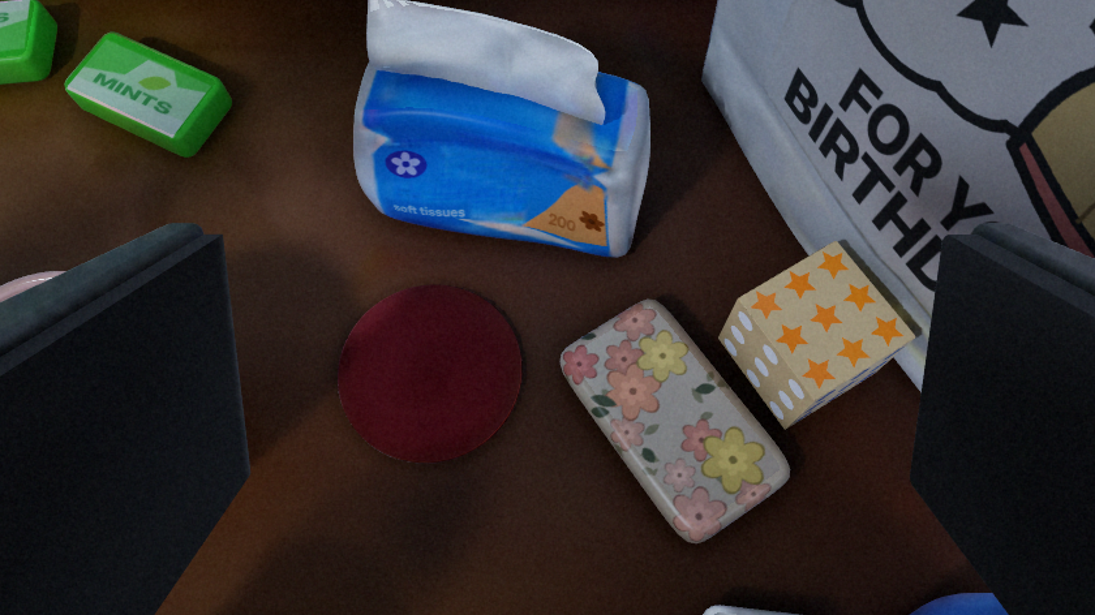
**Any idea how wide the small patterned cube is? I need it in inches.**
Looks like 2.9 inches.

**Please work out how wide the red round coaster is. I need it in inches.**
About 3.6 inches, judging by the image.

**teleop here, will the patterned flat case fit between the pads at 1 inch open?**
No.

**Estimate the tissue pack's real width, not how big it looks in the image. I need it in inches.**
5.4 inches wide.

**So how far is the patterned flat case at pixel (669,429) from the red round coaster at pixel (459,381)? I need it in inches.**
4.1 inches

